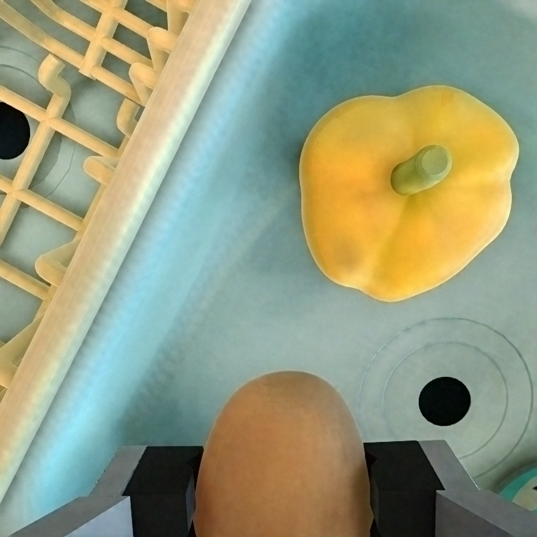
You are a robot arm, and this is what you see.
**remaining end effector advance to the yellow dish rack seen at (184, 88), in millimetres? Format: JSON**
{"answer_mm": 17}

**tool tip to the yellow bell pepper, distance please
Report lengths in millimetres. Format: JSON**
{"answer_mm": 65}

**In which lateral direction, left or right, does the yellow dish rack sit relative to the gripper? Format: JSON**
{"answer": "left"}

